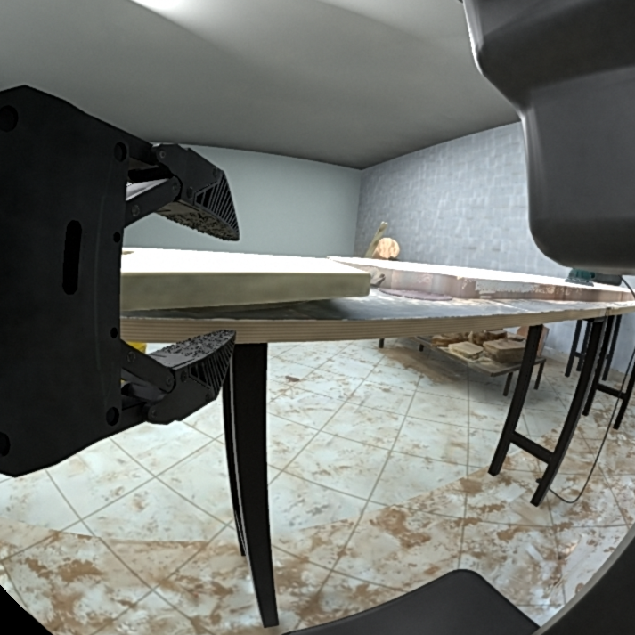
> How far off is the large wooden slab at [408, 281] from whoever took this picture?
Roughly 20.7 in
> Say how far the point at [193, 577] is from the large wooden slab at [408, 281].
Roughly 46.7 in
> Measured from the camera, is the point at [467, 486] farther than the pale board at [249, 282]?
Yes
